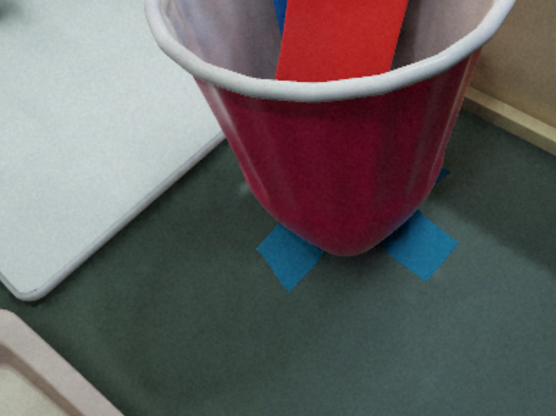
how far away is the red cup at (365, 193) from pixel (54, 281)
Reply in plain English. Looks like 0.143 m.
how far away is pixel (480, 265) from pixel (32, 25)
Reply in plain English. Looks like 0.295 m.
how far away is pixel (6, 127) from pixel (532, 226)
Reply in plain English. Looks like 0.264 m.
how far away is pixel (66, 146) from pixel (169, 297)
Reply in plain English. Looks like 0.102 m.
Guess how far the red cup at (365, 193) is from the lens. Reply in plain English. Maybe 0.154 m.
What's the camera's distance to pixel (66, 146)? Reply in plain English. 0.261 m or so.
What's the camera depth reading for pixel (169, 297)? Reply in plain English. The camera is 0.213 m from pixel (169, 297).
